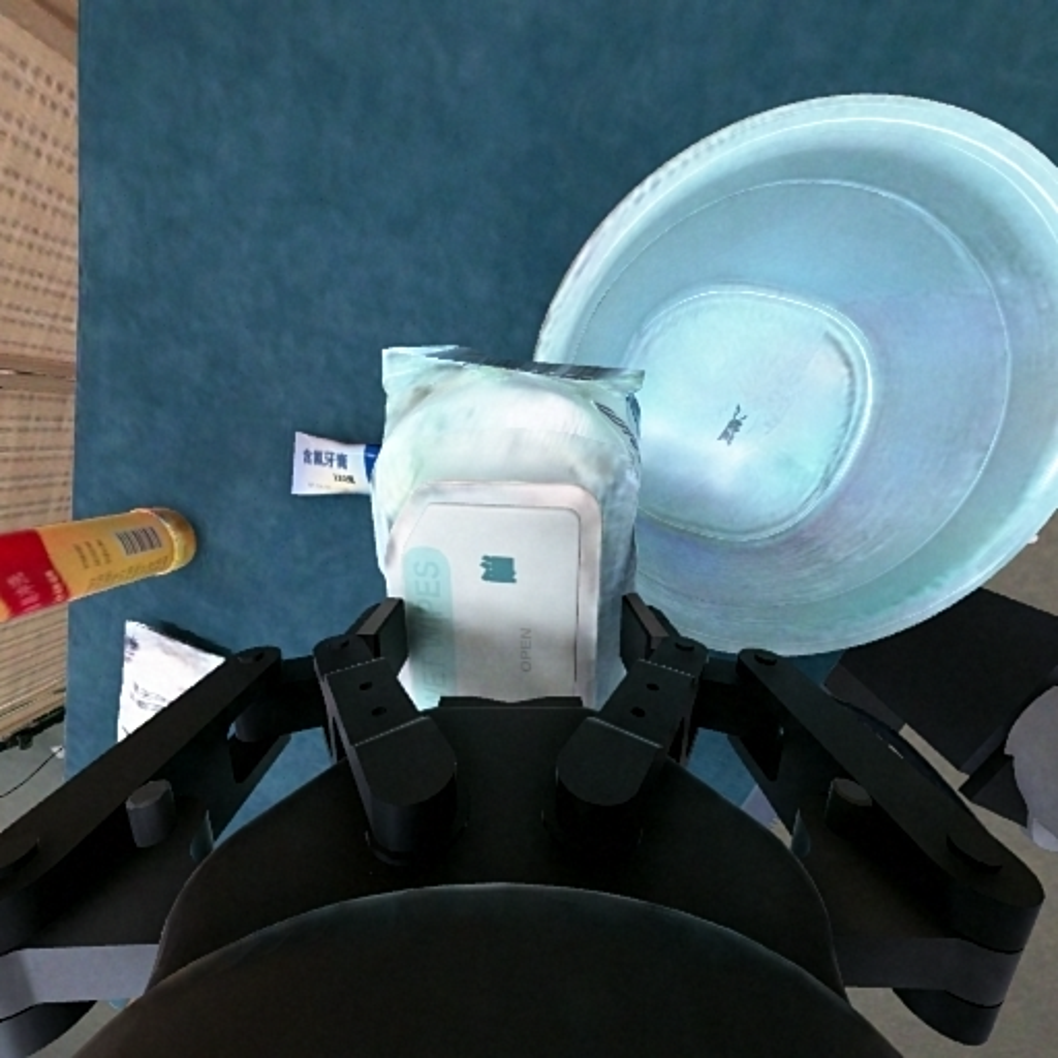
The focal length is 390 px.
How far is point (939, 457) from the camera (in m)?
0.228
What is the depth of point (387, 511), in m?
0.141
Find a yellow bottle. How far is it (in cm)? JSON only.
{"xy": [170, 542], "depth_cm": 35.5}
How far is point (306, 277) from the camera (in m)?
0.309
